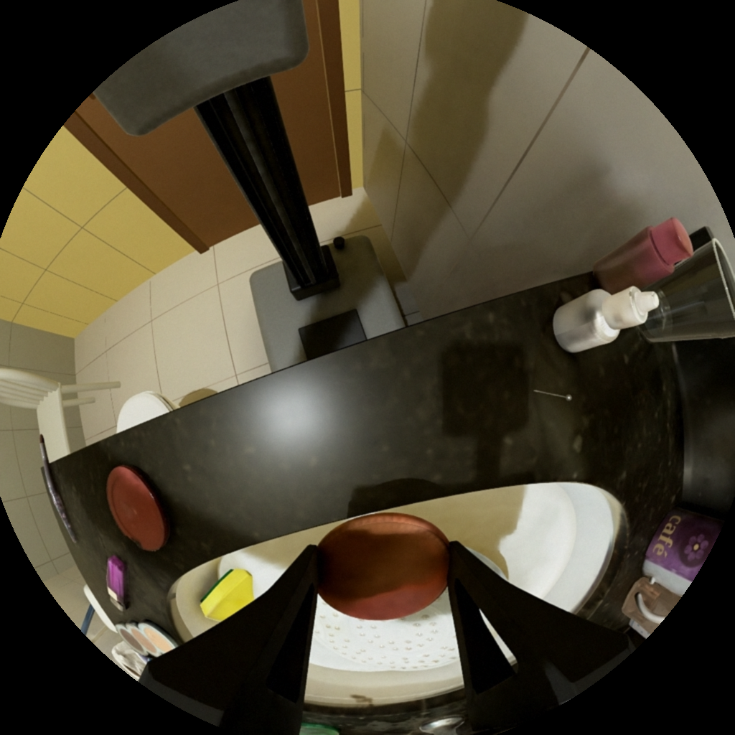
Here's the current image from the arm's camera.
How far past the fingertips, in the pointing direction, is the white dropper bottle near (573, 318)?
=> 48 mm
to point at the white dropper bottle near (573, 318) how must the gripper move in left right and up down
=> Right by 106 mm, up by 91 mm
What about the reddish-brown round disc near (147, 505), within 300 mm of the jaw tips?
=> Yes
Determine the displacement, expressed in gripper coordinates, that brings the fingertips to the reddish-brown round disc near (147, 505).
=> Left by 148 mm, down by 23 mm, forward by 25 mm
